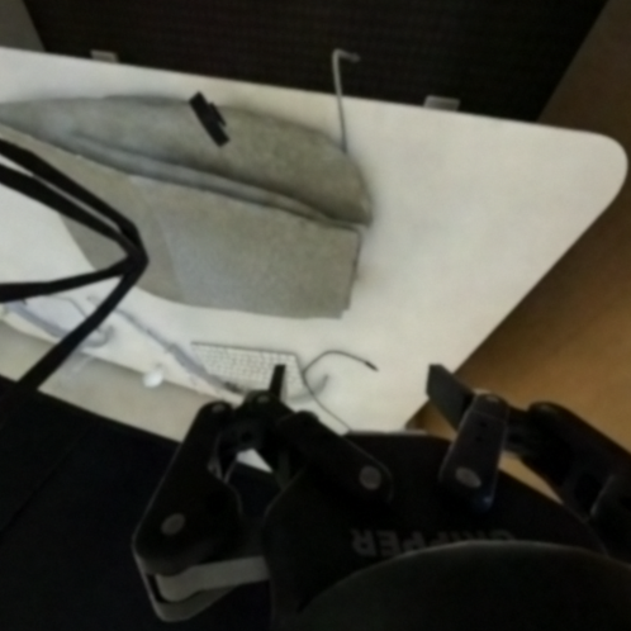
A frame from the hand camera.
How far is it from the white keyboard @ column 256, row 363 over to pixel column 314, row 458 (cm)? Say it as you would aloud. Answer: fifty-one centimetres
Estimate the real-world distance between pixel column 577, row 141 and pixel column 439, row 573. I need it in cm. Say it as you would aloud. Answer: thirty-three centimetres
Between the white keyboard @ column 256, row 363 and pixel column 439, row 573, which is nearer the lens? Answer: pixel column 439, row 573
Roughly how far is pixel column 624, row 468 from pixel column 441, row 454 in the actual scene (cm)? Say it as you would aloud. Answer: five centimetres
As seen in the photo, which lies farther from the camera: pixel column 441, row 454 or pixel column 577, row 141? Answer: pixel column 577, row 141
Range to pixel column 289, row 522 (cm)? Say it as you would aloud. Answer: six centimetres
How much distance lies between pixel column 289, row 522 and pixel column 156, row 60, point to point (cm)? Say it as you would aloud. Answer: one hundred thirty-eight centimetres
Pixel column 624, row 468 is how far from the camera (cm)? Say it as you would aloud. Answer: seven centimetres
